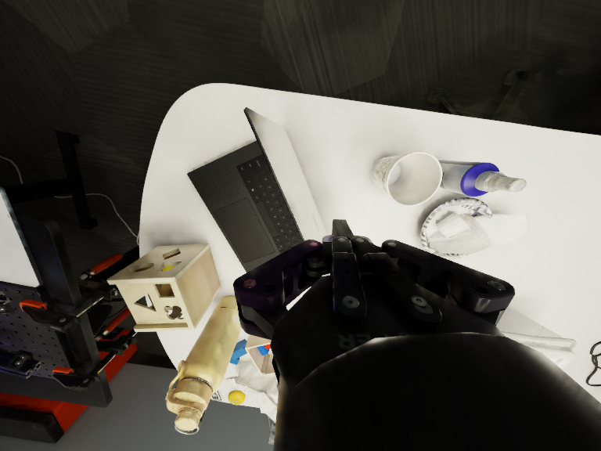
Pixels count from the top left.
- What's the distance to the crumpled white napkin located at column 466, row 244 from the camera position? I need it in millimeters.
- 439 mm
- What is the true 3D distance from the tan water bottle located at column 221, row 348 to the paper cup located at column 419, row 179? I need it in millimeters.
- 536 mm
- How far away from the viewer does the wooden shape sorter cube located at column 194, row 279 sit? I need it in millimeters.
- 423 mm
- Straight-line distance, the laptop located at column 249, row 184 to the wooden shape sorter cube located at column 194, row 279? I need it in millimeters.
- 244 mm
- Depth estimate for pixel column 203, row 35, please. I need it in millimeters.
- 911 mm
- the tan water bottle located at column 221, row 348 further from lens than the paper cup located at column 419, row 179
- Yes
